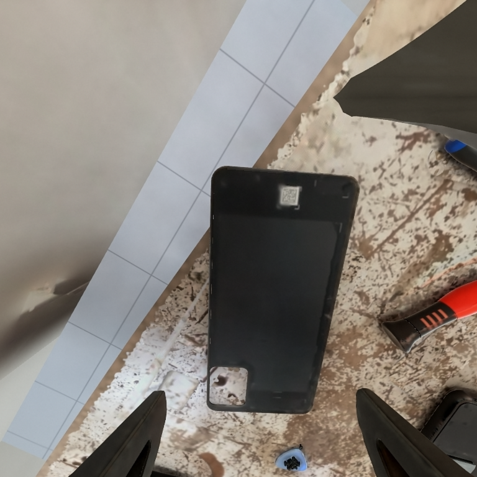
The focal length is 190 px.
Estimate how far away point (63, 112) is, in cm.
35.8
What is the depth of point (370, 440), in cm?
7.5
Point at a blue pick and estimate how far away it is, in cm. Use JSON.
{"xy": [296, 450], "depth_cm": 13.8}
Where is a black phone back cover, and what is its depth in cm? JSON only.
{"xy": [268, 222], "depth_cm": 9.6}
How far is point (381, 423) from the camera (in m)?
0.069
